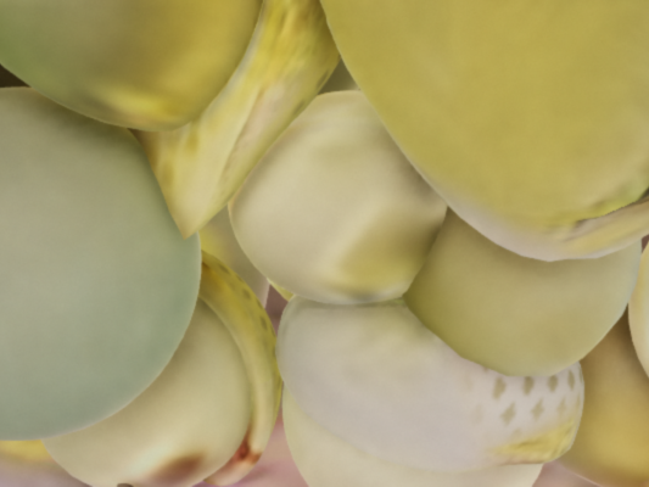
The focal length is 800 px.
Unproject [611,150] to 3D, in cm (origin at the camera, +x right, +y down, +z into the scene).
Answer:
(5.1, -1.7, 14.2)

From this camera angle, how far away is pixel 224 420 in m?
0.265

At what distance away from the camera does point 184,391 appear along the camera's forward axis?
25.4cm

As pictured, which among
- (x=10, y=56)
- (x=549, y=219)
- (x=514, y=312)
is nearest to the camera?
(x=549, y=219)

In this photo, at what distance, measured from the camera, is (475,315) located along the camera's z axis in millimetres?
211

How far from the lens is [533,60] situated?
14.9cm

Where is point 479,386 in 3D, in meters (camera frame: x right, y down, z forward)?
(0.043, 0.040, 0.223)

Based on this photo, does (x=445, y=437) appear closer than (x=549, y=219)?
No

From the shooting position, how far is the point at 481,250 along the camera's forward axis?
0.206 meters

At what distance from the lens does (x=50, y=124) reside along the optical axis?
8.20 inches

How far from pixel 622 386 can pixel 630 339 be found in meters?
0.016

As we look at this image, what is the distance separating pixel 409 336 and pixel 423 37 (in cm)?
9.3

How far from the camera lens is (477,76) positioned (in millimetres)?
154

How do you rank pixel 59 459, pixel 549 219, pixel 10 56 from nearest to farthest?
1. pixel 549 219
2. pixel 10 56
3. pixel 59 459

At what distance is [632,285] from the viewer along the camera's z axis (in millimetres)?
222

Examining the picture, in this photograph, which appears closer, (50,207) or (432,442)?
(50,207)

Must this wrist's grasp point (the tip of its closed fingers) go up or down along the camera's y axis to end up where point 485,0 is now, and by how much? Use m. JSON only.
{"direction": "up", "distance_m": 0.035}

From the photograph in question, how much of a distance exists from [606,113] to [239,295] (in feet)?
0.508

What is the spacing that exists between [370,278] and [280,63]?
0.064 m

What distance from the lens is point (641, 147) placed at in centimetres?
14.1

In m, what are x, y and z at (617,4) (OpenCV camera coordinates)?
(0.052, -0.043, 0.142)

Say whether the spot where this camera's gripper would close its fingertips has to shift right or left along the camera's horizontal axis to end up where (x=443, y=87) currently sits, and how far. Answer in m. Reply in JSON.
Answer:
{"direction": "right", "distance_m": 0.024}

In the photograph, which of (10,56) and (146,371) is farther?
(146,371)

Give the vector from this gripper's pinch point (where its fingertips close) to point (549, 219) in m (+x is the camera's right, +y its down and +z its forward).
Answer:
(0.044, 0.006, 0.066)

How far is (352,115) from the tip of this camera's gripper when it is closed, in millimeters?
123

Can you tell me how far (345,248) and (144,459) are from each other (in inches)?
4.15

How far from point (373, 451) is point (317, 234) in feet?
0.226
